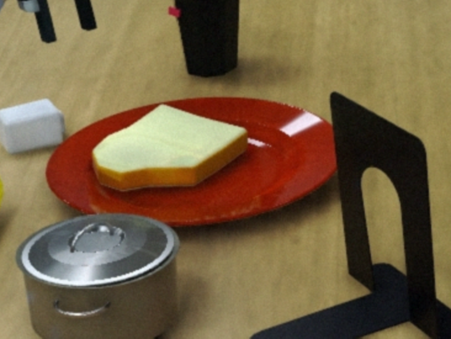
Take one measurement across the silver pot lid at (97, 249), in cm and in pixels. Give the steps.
Actual size ≈ 11.3 cm
Edges: (21, 259), (174, 240)
Apparent size = √((174 - 21)² + (259 - 240)²) = 154 px
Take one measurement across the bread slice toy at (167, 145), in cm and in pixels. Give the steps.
Actual size ≈ 13.7 cm
Edges: (92, 151), (247, 140)
Apparent size = √((247 - 92)² + (151 - 140)²) = 155 px
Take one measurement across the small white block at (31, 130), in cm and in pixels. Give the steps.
Actual size ≈ 4.5 cm
Edges: (25, 103), (36, 150)
Apparent size = √((36 - 25)² + (150 - 103)²) = 48 px
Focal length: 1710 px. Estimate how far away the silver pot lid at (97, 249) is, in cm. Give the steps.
Distance from the camera = focal length × actual size / apparent size = 1710 × 11.3 / 154 = 125.5 cm
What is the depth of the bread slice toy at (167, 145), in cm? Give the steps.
Distance from the camera = focal length × actual size / apparent size = 1710 × 13.7 / 155 = 151.1 cm
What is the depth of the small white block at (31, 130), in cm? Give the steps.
Distance from the camera = focal length × actual size / apparent size = 1710 × 4.5 / 48 = 160.3 cm
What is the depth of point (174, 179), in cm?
145.0
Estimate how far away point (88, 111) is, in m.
1.65
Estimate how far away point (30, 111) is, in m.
1.57
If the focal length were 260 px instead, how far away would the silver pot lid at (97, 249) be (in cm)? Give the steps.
Distance from the camera = focal length × actual size / apparent size = 260 × 11.3 / 154 = 19.1 cm
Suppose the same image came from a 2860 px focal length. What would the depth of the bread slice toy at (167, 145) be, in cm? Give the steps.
Distance from the camera = focal length × actual size / apparent size = 2860 × 13.7 / 155 = 252.8 cm
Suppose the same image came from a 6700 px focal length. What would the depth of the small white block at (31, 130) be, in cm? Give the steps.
Distance from the camera = focal length × actual size / apparent size = 6700 × 4.5 / 48 = 628.1 cm
